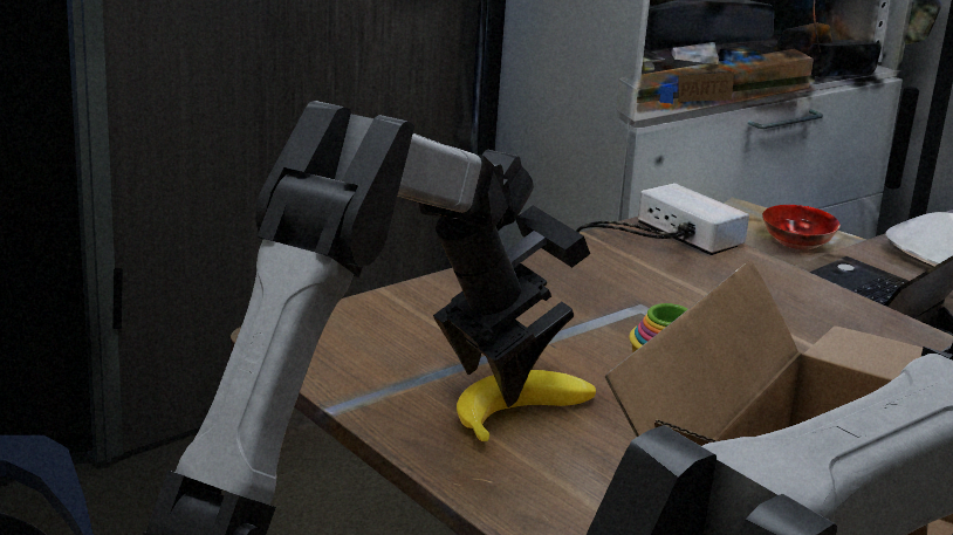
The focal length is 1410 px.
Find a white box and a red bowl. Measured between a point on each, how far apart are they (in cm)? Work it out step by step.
White box: pixel (676, 200), depth ≈ 195.5 cm
Red bowl: pixel (816, 232), depth ≈ 268.2 cm
Offset across the image ≈ 38.6 cm
Depth offset = 268.2 - 195.5 = 72.7 cm
Straight-line distance = sqrt(offset across the image^2 + depth offset^2) = sqrt(38.6^2 + 72.7^2) = 82.3 cm
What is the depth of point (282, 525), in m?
2.808
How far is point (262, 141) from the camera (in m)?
2.937
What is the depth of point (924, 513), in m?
0.638
